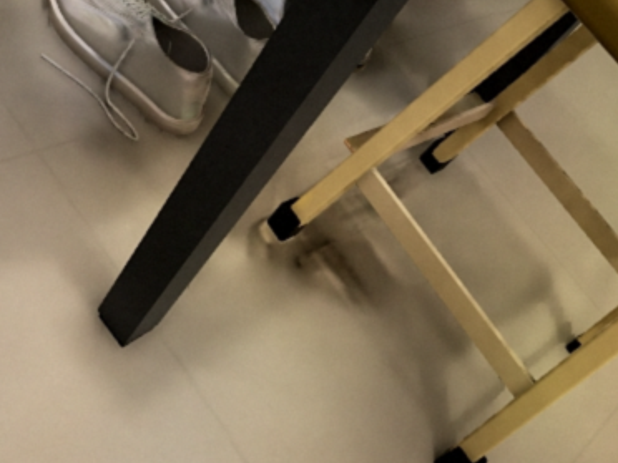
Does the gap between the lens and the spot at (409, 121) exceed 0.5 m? Yes.
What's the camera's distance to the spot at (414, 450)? 0.856 m.
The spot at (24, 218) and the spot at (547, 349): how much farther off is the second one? 0.266 m.
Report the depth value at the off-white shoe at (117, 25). 0.876 m.
